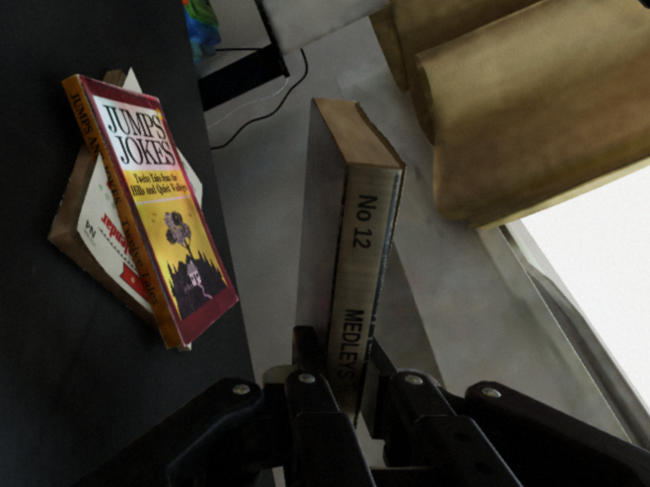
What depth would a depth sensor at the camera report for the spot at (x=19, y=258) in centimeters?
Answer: 20.0
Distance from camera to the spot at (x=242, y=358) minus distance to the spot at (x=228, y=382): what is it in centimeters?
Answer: 30.5
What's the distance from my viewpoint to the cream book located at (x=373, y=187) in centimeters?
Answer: 11.4
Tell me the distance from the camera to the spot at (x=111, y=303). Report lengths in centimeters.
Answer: 25.8
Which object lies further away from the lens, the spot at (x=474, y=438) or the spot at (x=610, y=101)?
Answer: spot at (x=610, y=101)
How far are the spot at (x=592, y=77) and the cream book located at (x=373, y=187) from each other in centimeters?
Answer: 59.8
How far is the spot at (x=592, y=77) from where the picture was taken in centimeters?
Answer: 59.6
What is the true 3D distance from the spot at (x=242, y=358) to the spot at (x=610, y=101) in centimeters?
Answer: 54.7
